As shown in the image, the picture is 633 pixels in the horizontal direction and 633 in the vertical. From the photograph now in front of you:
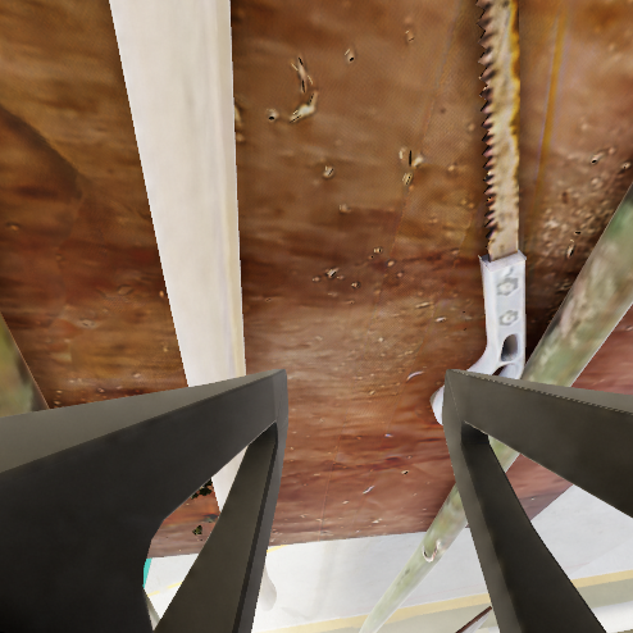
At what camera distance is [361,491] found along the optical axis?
1.058 feet

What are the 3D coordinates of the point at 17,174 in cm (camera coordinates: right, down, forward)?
(-10.1, -4.8, 13.6)

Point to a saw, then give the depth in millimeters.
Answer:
[500, 137], 134 millimeters

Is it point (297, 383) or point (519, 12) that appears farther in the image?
point (297, 383)

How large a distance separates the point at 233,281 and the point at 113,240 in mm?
55

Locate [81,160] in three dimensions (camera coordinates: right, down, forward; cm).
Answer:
(-7.9, -5.3, 13.5)

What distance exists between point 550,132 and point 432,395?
0.160 m

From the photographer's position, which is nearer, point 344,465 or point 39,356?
point 39,356

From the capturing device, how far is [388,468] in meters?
0.301

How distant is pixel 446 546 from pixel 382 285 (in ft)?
1.069

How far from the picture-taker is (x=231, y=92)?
0.106m

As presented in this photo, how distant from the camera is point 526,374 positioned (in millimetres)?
215

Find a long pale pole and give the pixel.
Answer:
(180, 165)

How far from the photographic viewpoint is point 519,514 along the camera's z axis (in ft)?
0.209

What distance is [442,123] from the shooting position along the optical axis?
0.135m

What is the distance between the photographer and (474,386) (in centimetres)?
6.8

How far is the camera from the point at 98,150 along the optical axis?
133 mm

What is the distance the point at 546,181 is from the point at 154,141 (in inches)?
5.84

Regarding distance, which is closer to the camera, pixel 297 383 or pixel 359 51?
pixel 359 51
